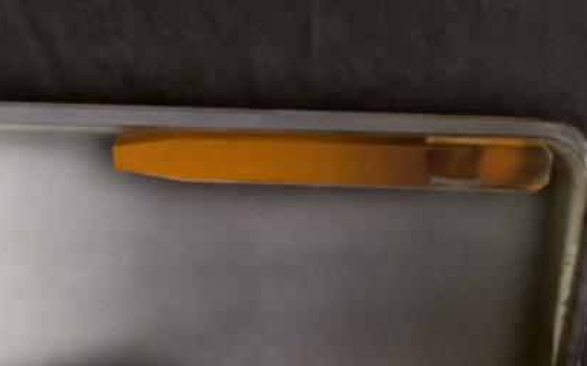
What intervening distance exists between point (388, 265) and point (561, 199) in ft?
0.14

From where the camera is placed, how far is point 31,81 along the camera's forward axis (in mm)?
131

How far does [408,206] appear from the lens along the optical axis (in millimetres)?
140

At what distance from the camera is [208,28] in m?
0.13

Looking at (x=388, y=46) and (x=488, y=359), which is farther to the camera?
(x=488, y=359)

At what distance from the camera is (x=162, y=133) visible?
12.6cm

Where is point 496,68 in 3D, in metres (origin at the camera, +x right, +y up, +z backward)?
(0.045, 0.025, -0.134)

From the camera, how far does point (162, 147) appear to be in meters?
0.12

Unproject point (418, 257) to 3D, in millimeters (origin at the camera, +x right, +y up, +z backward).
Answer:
(30, -18, -144)

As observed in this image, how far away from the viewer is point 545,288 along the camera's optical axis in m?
0.14

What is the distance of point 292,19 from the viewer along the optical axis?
0.13 meters

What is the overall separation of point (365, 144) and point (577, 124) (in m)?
0.05

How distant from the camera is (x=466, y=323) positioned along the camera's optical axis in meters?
0.15

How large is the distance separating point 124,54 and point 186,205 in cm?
3.5

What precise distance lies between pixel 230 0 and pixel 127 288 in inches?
2.69

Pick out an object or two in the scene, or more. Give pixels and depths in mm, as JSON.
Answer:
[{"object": "utility knife", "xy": [413, 160], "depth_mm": 128}]

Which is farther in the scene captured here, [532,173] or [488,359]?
[488,359]
